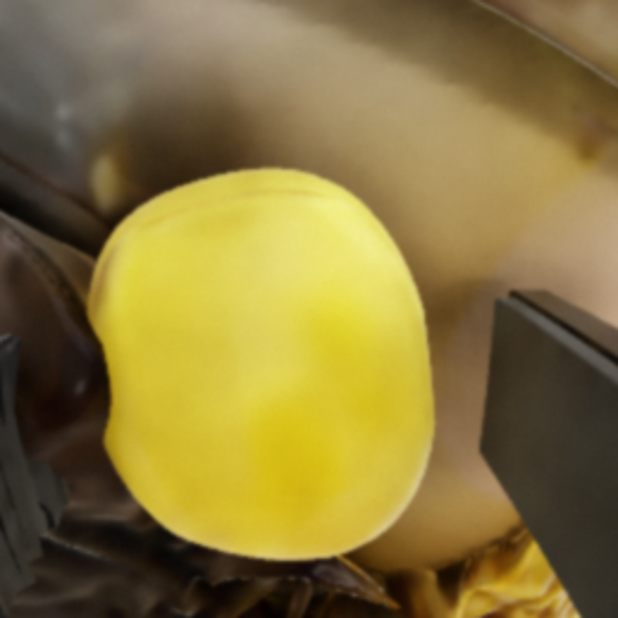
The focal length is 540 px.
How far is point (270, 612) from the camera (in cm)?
19.8
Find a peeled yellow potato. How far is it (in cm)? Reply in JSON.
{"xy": [313, 323], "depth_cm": 6.2}
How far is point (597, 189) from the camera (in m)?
0.08
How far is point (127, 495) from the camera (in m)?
0.09
